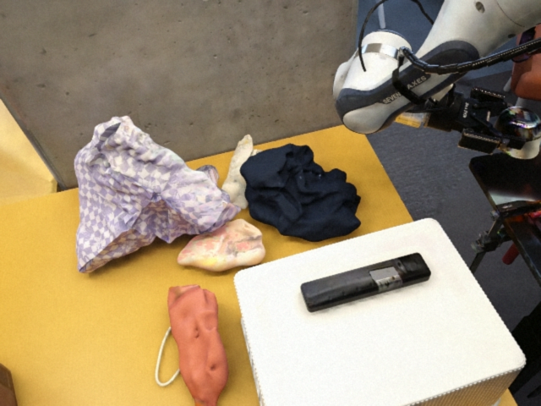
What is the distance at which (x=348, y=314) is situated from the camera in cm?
69.4

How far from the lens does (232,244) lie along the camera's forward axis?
90.8 cm

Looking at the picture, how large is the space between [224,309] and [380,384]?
1.176ft

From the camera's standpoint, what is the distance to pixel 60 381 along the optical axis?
0.822 m

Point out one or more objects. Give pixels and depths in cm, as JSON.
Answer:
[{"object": "dark navy clothing", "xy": [275, 187], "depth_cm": 92.8}, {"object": "black rectangular case", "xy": [348, 287], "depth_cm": 68.9}, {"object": "peach cloth", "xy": [212, 249], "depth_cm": 91.0}, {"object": "salmon-red crumpled fabric", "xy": [199, 326], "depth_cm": 78.4}]

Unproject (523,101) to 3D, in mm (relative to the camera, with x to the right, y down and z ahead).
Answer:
(1064, -428, 1906)

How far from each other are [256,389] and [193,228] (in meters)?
0.334

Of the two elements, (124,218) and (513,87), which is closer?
(124,218)

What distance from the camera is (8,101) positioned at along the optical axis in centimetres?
91.6

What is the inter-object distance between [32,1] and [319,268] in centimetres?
67.2

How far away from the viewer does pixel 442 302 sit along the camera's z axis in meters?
0.687

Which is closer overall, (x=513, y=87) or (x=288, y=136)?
(x=288, y=136)

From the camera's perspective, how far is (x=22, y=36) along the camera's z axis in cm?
82.5

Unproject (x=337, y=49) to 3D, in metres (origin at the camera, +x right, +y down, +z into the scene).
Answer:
(0.149, -0.341, 1.008)

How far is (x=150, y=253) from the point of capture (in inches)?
38.60

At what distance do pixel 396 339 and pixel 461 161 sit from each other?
1.575m

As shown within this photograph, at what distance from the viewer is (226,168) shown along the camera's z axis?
1.118 meters

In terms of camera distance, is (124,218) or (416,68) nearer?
(416,68)
